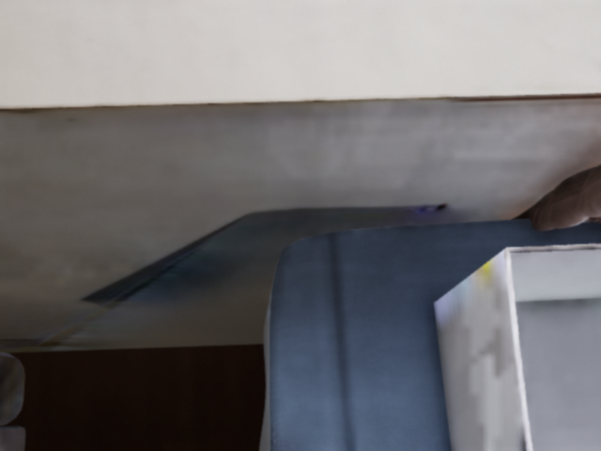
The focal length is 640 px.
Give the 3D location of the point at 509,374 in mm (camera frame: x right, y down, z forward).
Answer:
(77, 55, 236)

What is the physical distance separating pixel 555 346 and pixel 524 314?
23 mm

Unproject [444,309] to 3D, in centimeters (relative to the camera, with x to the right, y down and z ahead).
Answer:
(7.5, 4.4, 33.0)

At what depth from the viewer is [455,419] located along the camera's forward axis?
0.318 metres

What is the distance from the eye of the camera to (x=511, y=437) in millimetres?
236

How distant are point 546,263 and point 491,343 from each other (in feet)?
0.131

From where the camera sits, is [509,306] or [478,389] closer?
[509,306]

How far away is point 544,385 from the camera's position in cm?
33.9

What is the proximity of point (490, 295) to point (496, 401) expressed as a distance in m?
0.042

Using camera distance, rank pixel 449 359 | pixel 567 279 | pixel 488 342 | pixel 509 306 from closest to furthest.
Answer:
1. pixel 509 306
2. pixel 488 342
3. pixel 567 279
4. pixel 449 359

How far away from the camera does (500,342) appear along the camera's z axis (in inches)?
9.63

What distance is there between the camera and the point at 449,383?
328 millimetres

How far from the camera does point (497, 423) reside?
9.92 inches

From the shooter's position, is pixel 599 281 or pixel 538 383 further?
pixel 538 383

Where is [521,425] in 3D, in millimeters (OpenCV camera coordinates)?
(78, 70, 224)

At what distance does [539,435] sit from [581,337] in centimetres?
5.8

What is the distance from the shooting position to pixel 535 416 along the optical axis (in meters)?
0.334

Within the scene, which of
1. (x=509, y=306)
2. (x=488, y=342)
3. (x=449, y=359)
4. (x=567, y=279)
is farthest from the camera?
(x=449, y=359)

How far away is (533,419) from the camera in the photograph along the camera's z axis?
0.334 m

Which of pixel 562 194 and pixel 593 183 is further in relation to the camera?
pixel 562 194

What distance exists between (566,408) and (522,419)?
131 mm

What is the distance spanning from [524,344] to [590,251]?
11.5 centimetres

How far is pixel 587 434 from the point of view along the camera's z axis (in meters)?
0.332
